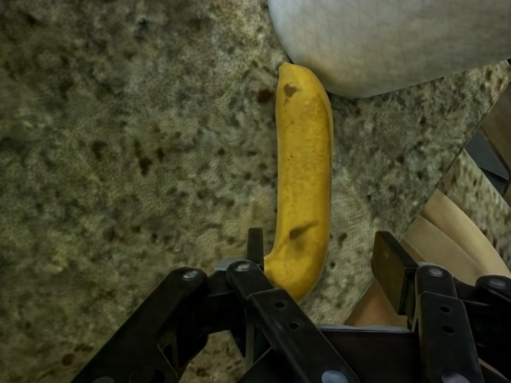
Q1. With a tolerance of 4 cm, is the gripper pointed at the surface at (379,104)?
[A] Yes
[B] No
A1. [B]

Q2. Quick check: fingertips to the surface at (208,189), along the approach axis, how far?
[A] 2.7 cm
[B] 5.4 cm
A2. [B]

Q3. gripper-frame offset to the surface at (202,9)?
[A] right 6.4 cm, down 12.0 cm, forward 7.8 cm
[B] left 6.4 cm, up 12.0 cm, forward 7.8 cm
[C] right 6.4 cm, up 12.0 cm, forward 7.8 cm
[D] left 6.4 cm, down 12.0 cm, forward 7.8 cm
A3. [B]

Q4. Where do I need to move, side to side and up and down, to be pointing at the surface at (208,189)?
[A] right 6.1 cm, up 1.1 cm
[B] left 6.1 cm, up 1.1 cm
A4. [B]

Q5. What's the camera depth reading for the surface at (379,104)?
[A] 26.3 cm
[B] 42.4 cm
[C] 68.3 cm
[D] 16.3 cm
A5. [A]

